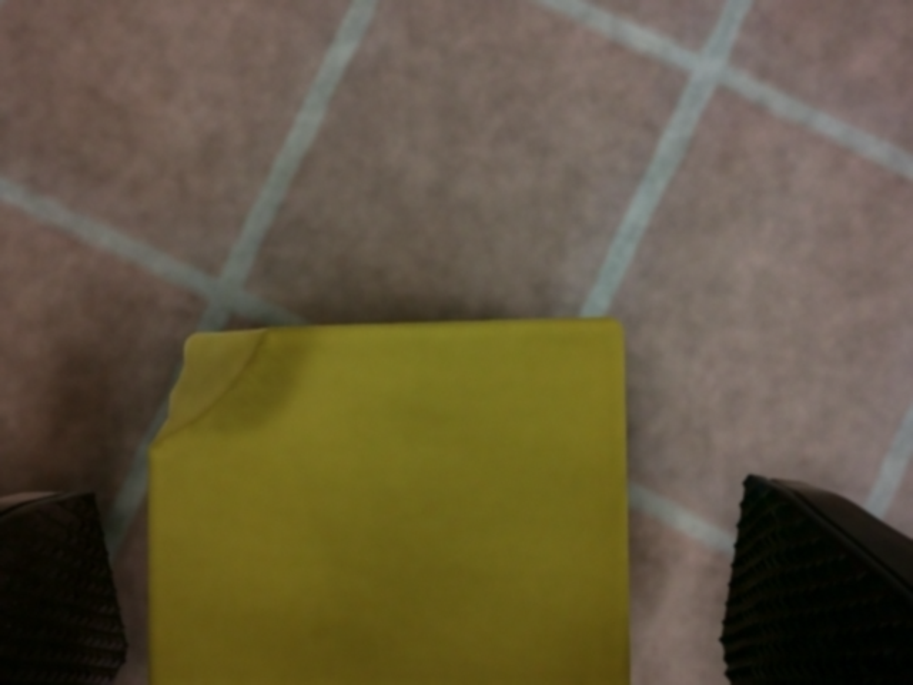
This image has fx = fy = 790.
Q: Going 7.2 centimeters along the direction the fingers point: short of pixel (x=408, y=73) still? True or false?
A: false
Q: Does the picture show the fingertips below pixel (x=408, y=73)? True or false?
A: true
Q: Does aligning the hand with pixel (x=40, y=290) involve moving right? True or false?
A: false
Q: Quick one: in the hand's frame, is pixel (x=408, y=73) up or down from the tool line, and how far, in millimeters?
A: up 41 millimeters
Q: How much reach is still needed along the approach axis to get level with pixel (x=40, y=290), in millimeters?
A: roughly 23 millimeters
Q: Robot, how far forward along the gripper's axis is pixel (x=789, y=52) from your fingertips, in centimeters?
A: roughly 3.5 centimeters
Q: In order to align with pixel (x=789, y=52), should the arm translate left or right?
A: right
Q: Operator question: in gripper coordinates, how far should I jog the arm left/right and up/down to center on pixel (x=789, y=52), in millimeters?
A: right 43 millimeters / up 43 millimeters
